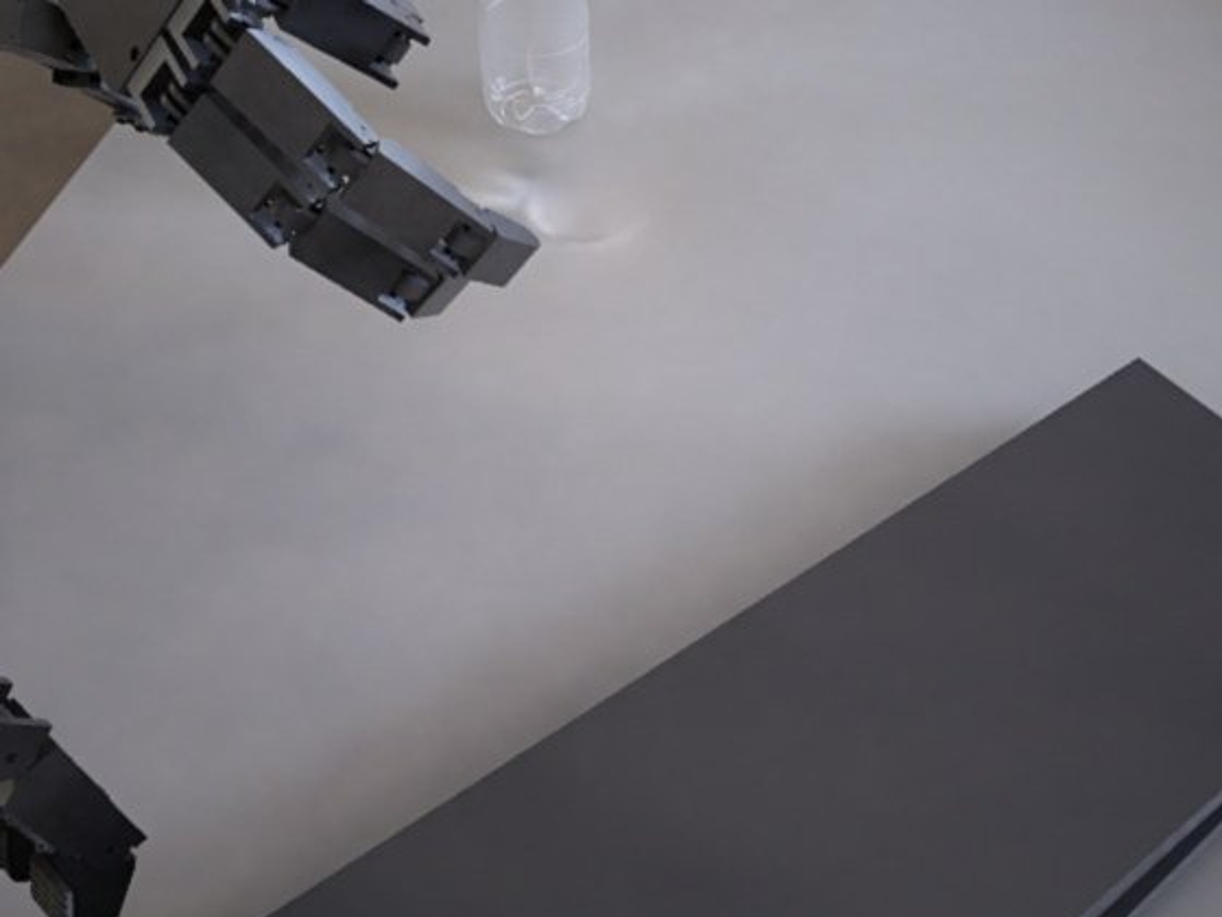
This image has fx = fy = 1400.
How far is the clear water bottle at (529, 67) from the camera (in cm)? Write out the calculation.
Real span ≈ 6.1 cm
Edge pixels: (480, 67), (588, 67)
Span in the image = 588 − 480 = 108 px
Distance from the camera = focal length × real span / span in the image = 1400 × 6.1 / 108 = 79.1 cm
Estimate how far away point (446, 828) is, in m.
0.479
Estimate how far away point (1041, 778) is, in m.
0.504
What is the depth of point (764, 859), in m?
0.478
